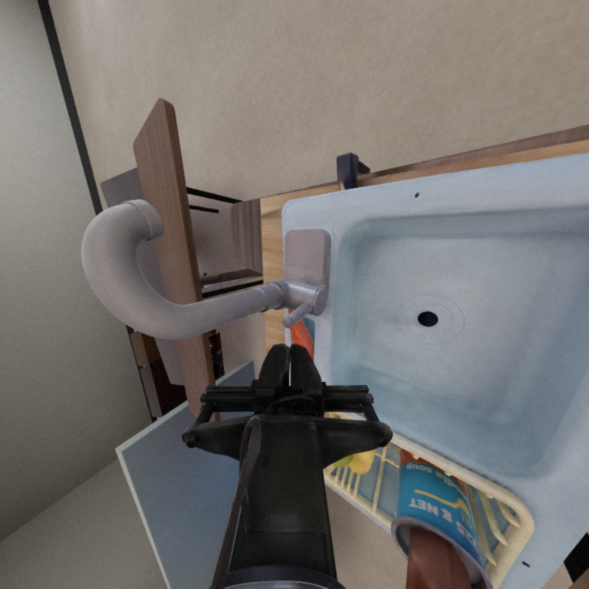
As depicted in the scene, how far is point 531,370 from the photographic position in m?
0.159

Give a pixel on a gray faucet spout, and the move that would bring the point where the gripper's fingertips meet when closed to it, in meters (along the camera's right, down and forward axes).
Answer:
(103, 267), offset (-0.084, -0.064, -0.068)

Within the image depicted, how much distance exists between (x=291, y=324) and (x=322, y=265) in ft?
0.257

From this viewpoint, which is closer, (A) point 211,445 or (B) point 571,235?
(A) point 211,445

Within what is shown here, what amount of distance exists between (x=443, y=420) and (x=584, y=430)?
89mm

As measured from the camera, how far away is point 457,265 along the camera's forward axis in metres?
0.175

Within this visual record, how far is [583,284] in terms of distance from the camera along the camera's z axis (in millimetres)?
130

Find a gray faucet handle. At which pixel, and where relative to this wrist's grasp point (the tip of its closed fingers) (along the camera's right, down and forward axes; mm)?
[299, 314], offset (7, -37, -16)

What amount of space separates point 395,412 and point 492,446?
77 mm

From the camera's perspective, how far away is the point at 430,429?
0.592 ft

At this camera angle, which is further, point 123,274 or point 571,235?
point 571,235

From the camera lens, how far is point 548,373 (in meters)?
0.144

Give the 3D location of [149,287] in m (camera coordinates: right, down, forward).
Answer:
(-0.075, -0.003, 0.093)

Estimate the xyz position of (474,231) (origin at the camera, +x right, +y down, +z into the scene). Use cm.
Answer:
(15.3, -5.4, 15.3)

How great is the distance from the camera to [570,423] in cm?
12.0

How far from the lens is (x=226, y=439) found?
87 mm

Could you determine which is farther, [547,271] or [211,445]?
[547,271]

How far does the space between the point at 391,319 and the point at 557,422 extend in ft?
0.424

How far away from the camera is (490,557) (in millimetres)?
157

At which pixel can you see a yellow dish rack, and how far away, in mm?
(525,528), 136 mm
